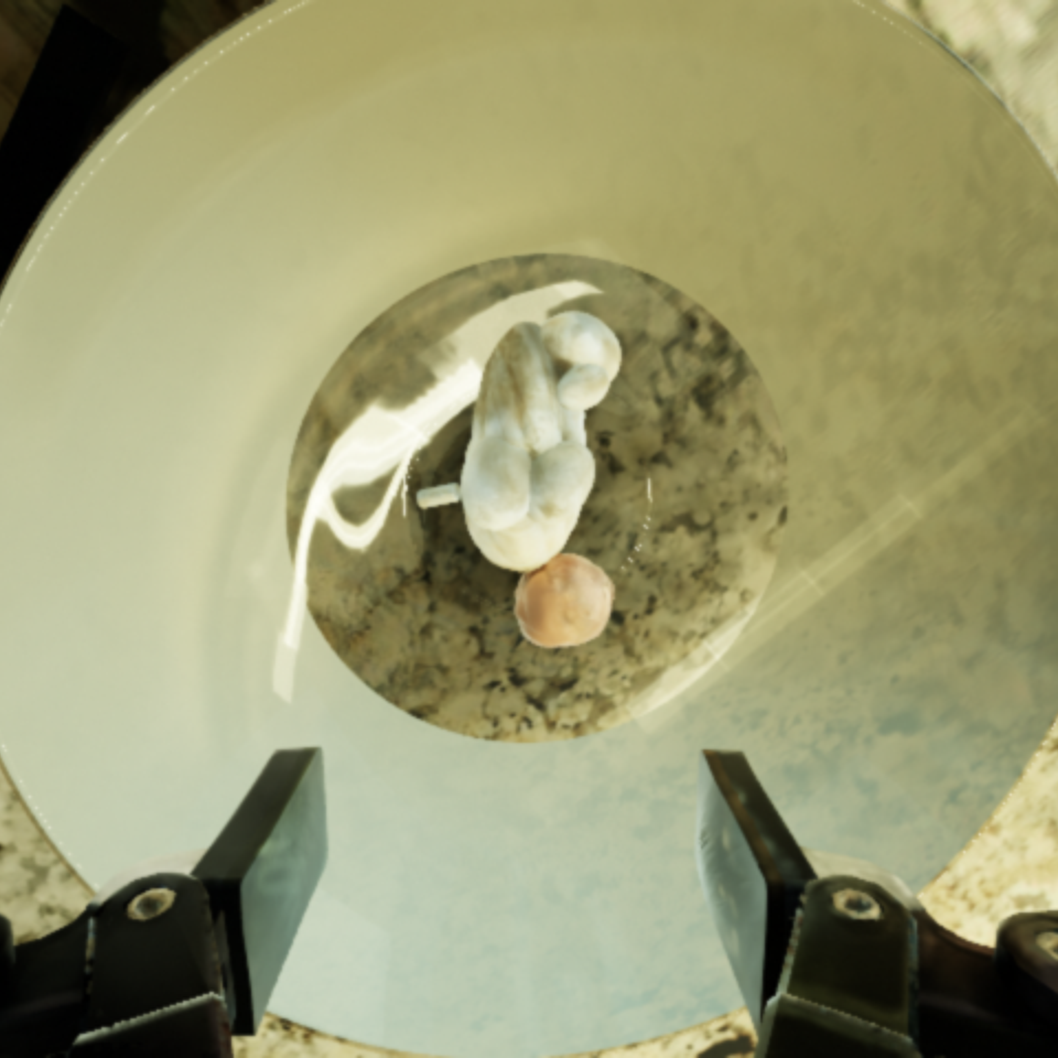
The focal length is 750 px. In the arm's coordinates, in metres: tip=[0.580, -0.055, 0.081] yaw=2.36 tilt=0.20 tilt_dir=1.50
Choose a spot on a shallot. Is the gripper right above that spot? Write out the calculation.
Shallot: at (574, 605)
Going straight down, the gripper lands at: (460, 529)
Gap right in the image ≈ 0.035 m
Gap up in the image ≈ -0.017 m
Image right, in the arm's axes = (cos(yaw), sin(yaw)) = (cos(2.36), sin(2.36)) = (-0.710, 0.704)
Image up, in the arm's axes = (-sin(yaw), cos(yaw)) = (-0.704, -0.710)
Move = gap right × image right + gap up × image up = 0.035 × (-0.710, 0.704) + (-0.017) × (-0.704, -0.710) = (-0.013, 0.037) m
New position = tip + move = (0.580, -0.055) + (-0.013, 0.037) = (0.567, -0.018) m
Length of the move = √((-0.013)² + 0.037²) = 0.039 m
Lined up (within 0.02 m)? 0.039 ≥ 0.02, so no
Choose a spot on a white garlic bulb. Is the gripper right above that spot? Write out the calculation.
White garlic bulb: at (541, 492)
Going straight down, the gripper lands at: (460, 529)
Gap right in the image ≈ 0.022 m
Gap up in the image ≈ 0.025 m
Image right, in the arm's axes = (cos(yaw), sin(yaw)) = (cos(2.36), sin(2.36)) = (-0.710, 0.704)
Image up, in the arm's axes = (-sin(yaw), cos(yaw)) = (-0.704, -0.710)
Move = gap right × image right + gap up × image up = 0.022 × (-0.710, 0.704) + 0.025 × (-0.704, -0.710) = (-0.033, -0.002) m
New position = tip + move = (0.580, -0.055) + (-0.033, -0.002) = (0.547, -0.057) m
Length of the move = √((-0.033)² + (-0.002)²) = 0.033 m
Lined up (within 0.02 m)? 0.033 ≥ 0.02, so no
